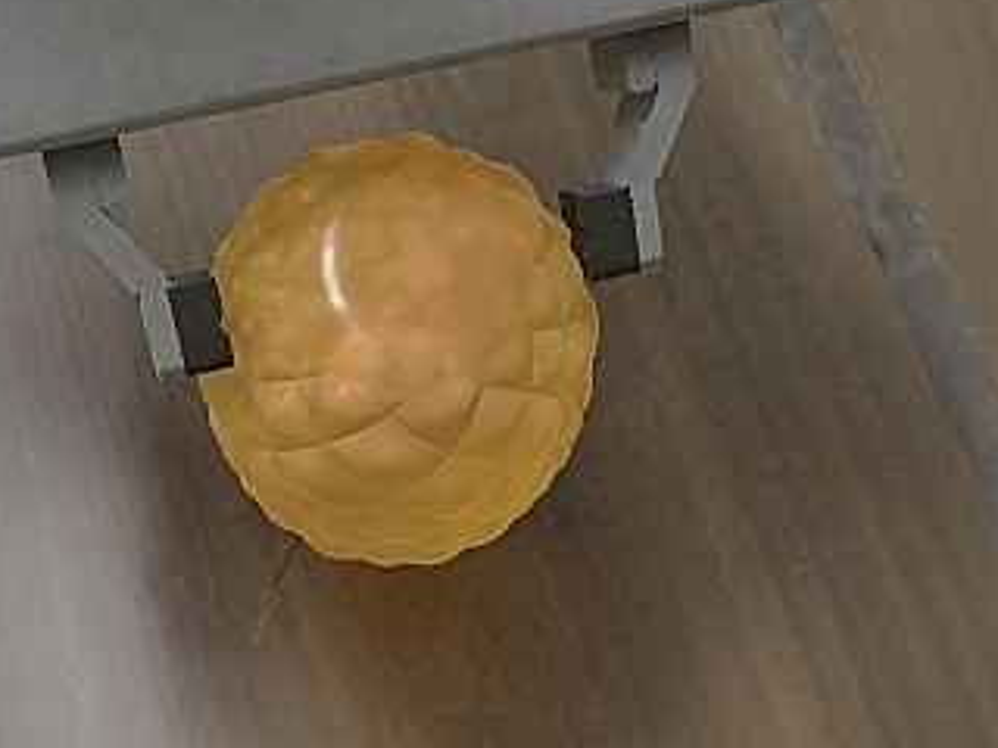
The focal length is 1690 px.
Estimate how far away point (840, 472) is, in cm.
46.6
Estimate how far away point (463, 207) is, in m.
0.33
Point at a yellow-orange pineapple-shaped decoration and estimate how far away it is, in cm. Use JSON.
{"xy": [397, 303], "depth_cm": 31.8}
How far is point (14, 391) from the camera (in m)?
0.47
